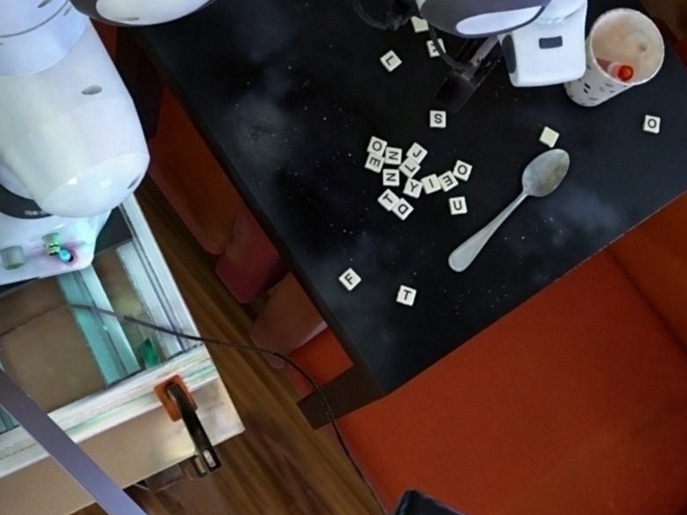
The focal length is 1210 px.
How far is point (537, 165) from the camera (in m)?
1.417
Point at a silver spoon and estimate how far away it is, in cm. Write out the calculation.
Pixel: (550, 172)
Edges: (450, 267), (566, 152)
Size in the image = √((566 − 450)² + (267 − 152)²) = 163 px
True size ≈ 19.7 cm
Distance = focal length × true size / size in the image = 1210 × 19.7 / 163 = 146.2 cm
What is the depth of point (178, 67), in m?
1.364
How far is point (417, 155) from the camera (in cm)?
139.5
